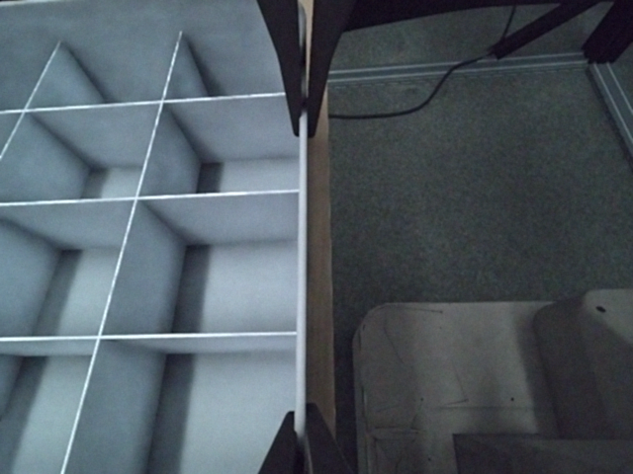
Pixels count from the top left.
<question>Does the spot at pixel (609, 18) sit beyond the 500 mm mark from the camera? Answer yes or no.</question>
<answer>Yes</answer>
<question>Tell me the distance from the viewpoint to the spot at pixel (275, 334).</question>
<answer>118 mm</answer>
<question>Would you say the spot at pixel (377, 51) lies more than 880 mm from where the camera is? Answer yes or no.</question>
<answer>Yes</answer>
<question>How far back is the spot at pixel (444, 167) relative to the spot at pixel (236, 55), as seen by the camera?</question>
<answer>728 mm</answer>
